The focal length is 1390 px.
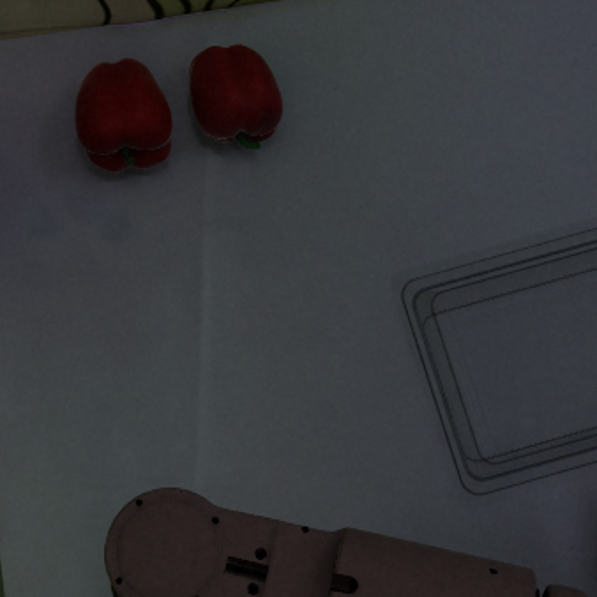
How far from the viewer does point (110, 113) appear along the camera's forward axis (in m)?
1.056

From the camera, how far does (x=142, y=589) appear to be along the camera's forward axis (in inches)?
27.30

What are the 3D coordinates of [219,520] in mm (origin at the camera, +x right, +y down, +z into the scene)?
(-40, 112, 709)

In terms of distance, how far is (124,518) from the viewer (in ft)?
2.324

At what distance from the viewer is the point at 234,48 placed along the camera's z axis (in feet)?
3.596

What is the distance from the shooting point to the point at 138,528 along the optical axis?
70.3 centimetres

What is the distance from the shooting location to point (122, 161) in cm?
109.7

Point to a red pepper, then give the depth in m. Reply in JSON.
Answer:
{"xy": [230, 82], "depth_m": 1.074}

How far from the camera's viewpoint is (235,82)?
3.530ft

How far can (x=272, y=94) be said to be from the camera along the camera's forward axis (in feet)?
3.561

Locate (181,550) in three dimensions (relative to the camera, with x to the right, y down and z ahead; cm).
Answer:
(-5.9, 12.6, 69.8)

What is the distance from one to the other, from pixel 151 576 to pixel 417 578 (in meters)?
0.131
